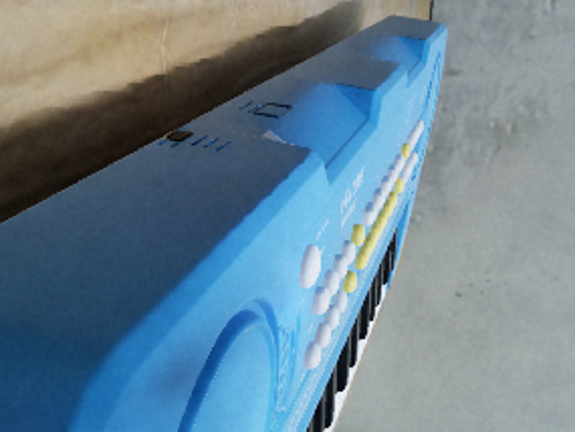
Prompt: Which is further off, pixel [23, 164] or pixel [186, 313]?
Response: Pixel [23, 164]

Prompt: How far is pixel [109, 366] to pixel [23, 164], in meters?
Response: 0.074 m

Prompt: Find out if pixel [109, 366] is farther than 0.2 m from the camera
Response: No

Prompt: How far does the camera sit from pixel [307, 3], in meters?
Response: 0.350 m

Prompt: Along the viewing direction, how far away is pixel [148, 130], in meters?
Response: 0.197 m

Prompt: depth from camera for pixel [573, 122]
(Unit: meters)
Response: 0.975 m

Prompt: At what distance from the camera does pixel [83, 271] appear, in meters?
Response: 0.098 m

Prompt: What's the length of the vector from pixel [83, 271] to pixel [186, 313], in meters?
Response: 0.014 m

